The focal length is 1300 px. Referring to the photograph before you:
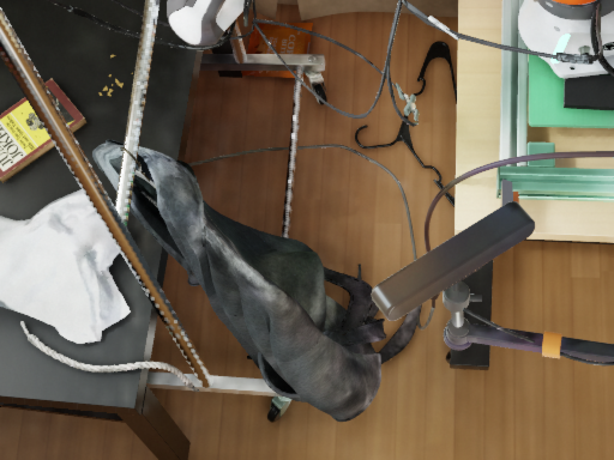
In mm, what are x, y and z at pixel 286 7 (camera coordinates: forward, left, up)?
(2904, 47, 496)

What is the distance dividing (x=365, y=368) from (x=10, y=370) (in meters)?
0.61

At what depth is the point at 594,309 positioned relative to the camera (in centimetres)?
257.9

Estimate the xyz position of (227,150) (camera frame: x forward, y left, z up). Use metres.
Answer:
(2.781, 0.170, 0.170)

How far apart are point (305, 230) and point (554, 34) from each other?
0.96 m

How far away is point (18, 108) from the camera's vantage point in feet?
7.61

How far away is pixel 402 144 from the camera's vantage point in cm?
275.2

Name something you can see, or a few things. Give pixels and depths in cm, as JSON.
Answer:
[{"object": "white rope", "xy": [77, 364], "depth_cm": 213.4}, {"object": "metal clothes rack", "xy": [7, 49], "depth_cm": 130.4}, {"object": "hanger", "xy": [443, 48], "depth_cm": 282.6}, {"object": "dark garment", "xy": [331, 353], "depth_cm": 209.8}]

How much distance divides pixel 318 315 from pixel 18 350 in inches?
19.86

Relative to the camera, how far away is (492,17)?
2.01m

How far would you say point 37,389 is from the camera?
7.006 feet

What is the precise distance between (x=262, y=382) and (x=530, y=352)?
1.757 feet

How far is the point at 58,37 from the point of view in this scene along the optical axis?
7.843ft

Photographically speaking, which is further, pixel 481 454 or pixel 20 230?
pixel 481 454

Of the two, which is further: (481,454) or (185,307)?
(185,307)

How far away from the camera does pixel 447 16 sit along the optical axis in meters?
2.84

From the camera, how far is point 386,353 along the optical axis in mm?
2560

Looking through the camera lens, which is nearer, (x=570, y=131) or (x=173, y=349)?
(x=570, y=131)
